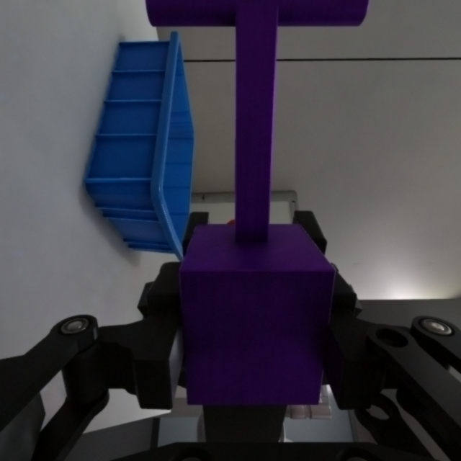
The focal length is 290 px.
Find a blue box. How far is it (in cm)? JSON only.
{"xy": [137, 186], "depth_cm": 25.9}
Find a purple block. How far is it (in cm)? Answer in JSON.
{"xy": [253, 296], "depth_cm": 5.7}
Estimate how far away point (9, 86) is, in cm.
17.4
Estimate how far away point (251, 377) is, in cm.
6.3
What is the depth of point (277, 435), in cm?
16.1
